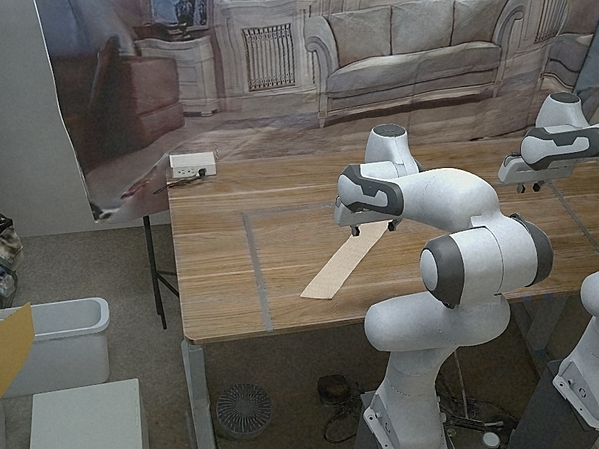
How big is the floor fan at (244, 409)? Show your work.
Actual size ≈ 21.1 cm
Opposite edges: (224, 430), (264, 389)
Apparent size = √((264 - 224)² + (430 - 389)²) = 57 px
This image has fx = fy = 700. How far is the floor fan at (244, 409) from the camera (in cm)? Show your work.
Distance = focal length × actual size / apparent size = 700 × 21.1 / 57 = 259.1 cm
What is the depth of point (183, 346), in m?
2.813
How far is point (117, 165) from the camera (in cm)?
221.6
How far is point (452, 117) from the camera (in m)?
2.406
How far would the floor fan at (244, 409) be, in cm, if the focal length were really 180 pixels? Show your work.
Distance = focal length × actual size / apparent size = 180 × 21.1 / 57 = 66.6 cm
